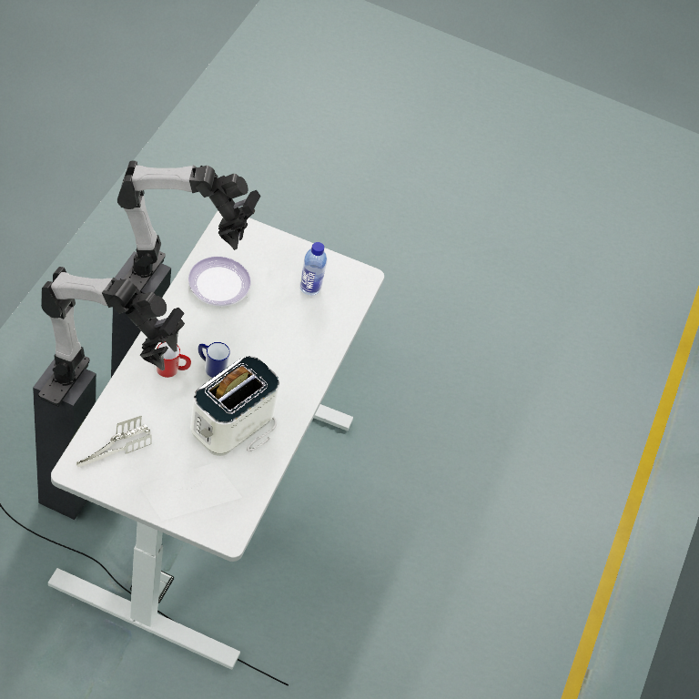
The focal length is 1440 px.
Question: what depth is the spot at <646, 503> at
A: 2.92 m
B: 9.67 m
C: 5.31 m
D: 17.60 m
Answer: C

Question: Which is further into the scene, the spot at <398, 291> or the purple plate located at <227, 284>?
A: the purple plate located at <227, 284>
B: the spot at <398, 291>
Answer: B

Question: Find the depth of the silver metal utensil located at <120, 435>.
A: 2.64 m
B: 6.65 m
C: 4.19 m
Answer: C

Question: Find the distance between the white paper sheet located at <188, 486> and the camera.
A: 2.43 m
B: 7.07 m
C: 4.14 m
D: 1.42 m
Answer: C

